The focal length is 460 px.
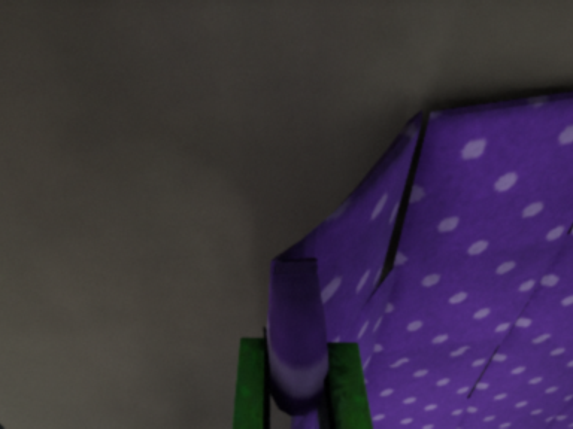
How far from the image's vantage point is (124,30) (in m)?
0.124

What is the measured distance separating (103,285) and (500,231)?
166 millimetres

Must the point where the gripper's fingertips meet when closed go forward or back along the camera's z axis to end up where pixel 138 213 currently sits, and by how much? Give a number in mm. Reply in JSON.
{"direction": "forward", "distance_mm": 52}

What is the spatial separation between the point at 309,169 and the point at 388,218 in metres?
0.033

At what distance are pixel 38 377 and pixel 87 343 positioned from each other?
0.041 m

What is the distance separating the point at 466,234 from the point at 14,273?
0.181m

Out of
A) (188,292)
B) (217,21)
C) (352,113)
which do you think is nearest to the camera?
(217,21)

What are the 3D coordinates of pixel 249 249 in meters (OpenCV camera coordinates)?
(-0.015, 0.014, 0.190)

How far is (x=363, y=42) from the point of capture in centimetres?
13.6

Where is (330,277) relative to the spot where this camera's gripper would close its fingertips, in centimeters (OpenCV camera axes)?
(1.1, -1.9, 1.6)

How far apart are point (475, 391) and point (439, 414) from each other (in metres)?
0.032

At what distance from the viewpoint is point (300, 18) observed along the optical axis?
129 mm

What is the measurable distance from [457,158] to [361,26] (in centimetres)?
5.7

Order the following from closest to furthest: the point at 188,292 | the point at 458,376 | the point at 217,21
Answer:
the point at 217,21, the point at 188,292, the point at 458,376

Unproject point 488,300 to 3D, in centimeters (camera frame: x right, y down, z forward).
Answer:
(9.9, 4.2, 23.1)

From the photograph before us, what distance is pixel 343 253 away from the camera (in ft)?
0.430

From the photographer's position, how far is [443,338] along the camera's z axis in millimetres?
249

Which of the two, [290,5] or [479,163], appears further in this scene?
[479,163]

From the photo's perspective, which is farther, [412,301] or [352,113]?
[412,301]

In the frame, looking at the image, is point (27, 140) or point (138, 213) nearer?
point (27, 140)

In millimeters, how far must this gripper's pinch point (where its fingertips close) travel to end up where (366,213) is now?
45

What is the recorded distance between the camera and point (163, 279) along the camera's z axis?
0.639 feet

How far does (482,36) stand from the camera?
14.1 centimetres

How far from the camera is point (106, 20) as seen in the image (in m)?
0.121

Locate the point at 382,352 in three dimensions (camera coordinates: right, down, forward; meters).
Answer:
(0.050, 0.072, 0.246)

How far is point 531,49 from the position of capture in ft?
0.481

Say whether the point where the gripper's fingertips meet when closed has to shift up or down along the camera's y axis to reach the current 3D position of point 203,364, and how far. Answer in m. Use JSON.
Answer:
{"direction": "down", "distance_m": 0.043}
